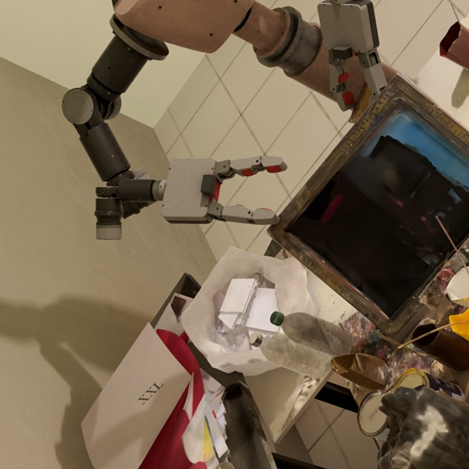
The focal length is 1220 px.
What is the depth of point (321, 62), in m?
3.136
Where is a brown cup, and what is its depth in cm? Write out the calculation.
Position in the image: (359, 369)
Opposite edges: (336, 356), (386, 380)
Size in pixels = √((386 − 336)² + (380 − 356)²) = 55 px
Actual size ≈ 12.0 cm
Depth = focal length × actual size ÷ size in pixels = 1220 × 12.0 ÷ 55 = 266.2 cm
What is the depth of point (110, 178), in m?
3.033
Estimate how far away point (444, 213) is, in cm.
258.2
